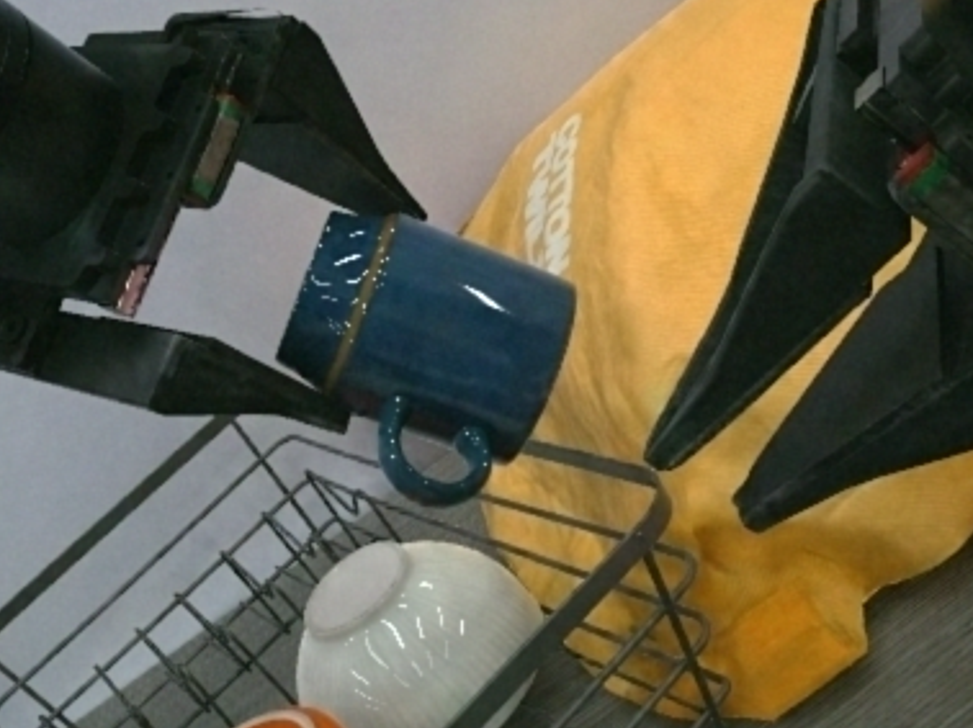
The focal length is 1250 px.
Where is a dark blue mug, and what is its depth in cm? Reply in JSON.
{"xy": [495, 356], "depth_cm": 37.0}
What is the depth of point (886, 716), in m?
0.45
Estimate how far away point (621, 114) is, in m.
0.62
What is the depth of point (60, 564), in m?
0.73
